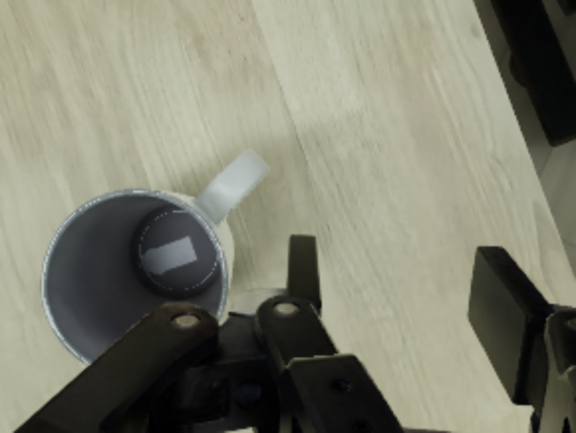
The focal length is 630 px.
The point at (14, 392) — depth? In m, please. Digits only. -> 0.42
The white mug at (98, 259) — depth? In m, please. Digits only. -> 0.35
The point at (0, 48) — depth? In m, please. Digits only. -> 0.40
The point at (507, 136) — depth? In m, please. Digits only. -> 0.41
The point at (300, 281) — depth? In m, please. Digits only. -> 0.14
